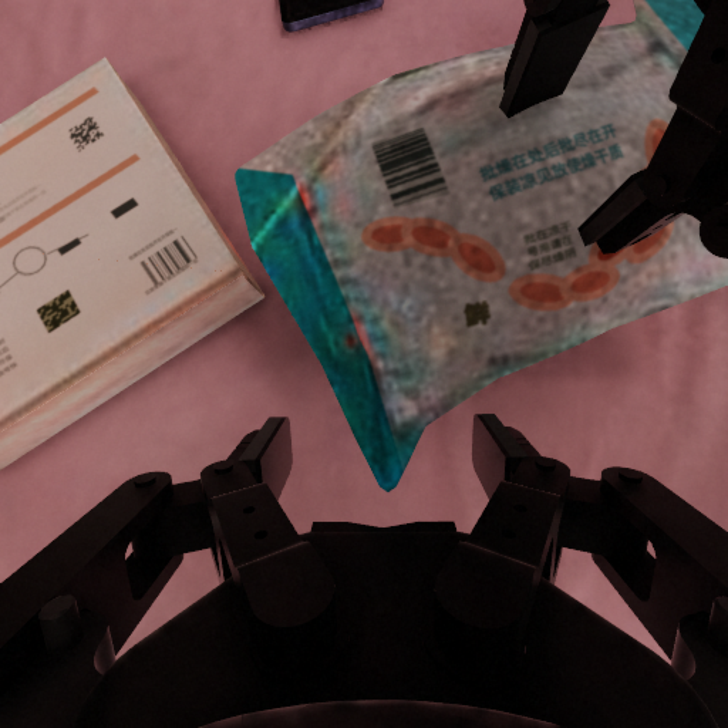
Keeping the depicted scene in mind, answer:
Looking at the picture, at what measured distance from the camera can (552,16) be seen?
0.370ft

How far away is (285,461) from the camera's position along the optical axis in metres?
0.144

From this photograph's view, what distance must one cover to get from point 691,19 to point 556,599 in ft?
0.749

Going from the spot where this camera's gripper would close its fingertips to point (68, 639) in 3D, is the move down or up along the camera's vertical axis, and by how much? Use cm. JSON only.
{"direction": "down", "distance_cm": 1.7}

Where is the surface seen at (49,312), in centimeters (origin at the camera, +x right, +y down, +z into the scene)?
(-17.6, -2.9, 22.3)

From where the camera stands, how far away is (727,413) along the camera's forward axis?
22.7 centimetres

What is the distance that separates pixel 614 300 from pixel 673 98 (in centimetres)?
7.3

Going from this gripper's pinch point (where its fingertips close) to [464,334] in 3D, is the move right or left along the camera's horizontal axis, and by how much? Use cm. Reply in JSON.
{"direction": "right", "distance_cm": 3.1}

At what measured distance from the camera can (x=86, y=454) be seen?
0.248m

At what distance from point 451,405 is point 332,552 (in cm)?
8.8

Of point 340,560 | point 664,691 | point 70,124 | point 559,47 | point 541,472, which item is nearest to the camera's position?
point 664,691

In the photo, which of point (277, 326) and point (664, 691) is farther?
point (277, 326)

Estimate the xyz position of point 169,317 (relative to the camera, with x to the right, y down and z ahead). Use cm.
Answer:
(-10.6, -2.5, 21.7)

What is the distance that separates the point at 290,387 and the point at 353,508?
0.081 m

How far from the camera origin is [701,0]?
0.076m

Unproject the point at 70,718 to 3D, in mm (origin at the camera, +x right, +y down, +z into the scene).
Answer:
(-41, 50, 56)

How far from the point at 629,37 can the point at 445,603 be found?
0.213 m

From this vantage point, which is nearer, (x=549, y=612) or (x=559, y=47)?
(x=549, y=612)

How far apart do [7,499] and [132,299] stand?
15.4 centimetres

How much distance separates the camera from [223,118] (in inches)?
11.12

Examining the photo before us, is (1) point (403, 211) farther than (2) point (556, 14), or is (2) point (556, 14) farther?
(1) point (403, 211)

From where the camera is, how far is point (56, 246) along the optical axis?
229 millimetres

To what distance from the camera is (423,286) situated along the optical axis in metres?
0.148

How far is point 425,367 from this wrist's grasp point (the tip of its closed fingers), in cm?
3.2

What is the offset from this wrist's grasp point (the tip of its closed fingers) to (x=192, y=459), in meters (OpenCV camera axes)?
(-0.111, 0.030, 0.090)

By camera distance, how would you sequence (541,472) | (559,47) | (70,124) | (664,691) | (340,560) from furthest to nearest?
(70,124) → (559,47) → (541,472) → (340,560) → (664,691)

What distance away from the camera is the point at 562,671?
5.4cm
